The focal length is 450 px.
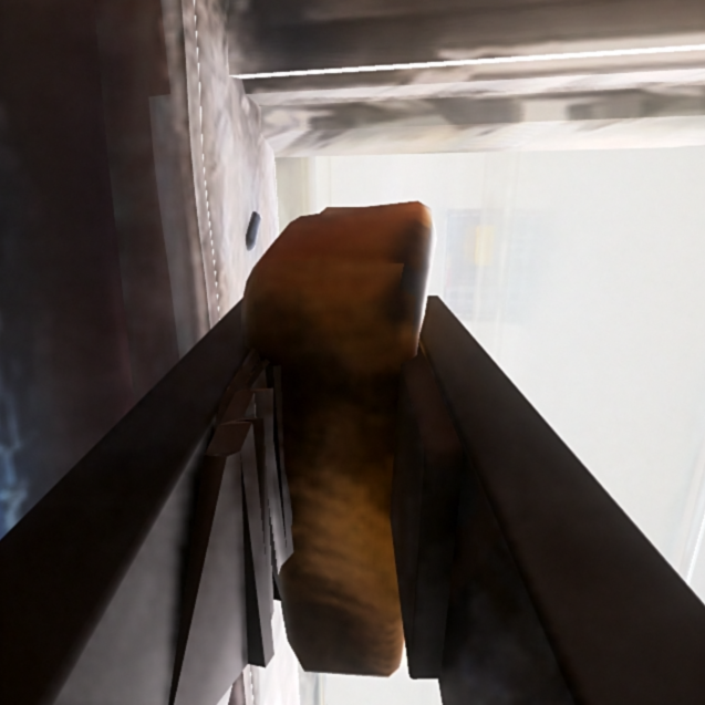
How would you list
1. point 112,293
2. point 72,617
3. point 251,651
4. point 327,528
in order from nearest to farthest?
point 72,617 → point 251,651 → point 327,528 → point 112,293

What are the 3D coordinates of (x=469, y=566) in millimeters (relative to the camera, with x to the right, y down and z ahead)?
(9, 16, 34)

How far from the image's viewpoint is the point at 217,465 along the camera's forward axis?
0.114ft

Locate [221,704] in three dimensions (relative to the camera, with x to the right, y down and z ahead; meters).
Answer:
(-0.012, 0.032, 0.042)

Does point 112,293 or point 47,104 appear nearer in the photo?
point 47,104

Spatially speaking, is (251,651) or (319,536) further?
(319,536)

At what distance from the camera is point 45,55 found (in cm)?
11.1

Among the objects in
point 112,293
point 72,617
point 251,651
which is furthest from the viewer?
point 112,293

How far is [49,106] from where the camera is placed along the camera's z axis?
0.115 meters

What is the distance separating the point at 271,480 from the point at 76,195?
0.377 feet

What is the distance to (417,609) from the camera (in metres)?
0.041

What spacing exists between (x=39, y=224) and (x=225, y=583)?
0.397 ft

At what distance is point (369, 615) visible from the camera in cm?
7.5

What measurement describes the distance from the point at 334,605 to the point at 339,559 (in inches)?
0.40

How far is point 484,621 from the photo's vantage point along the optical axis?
1.18 inches

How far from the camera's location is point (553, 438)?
3.5 centimetres

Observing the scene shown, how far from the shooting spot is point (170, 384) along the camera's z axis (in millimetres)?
45

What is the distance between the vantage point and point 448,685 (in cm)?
4.1

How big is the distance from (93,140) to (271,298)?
111 millimetres

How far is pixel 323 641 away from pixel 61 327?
0.110 meters

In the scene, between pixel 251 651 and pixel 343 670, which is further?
pixel 343 670

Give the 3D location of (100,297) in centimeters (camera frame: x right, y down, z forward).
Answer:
(-7.5, -1.7, 13.6)

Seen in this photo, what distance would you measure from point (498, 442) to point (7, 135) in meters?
0.134
